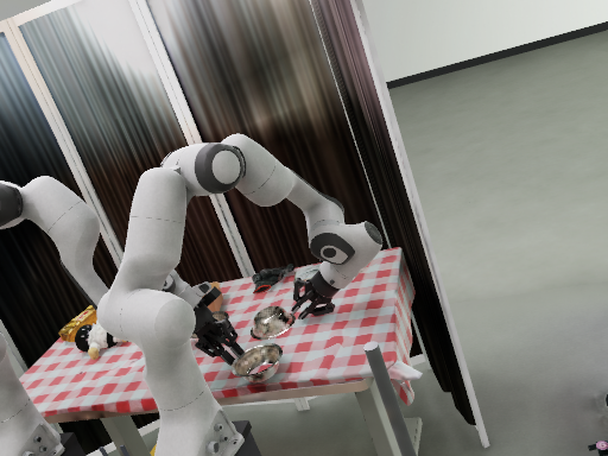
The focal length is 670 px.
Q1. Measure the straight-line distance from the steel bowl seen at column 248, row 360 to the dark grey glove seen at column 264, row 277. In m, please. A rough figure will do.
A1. 0.5

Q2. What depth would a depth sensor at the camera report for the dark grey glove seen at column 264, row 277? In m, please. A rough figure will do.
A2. 2.1

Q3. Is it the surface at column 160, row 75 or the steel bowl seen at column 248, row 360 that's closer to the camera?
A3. steel bowl seen at column 248, row 360

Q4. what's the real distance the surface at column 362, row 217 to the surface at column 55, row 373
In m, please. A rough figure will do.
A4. 1.1

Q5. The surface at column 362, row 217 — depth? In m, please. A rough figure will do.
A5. 2.3

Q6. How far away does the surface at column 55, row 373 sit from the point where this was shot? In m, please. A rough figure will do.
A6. 2.0

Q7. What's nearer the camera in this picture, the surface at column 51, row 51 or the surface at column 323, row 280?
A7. surface at column 323, row 280

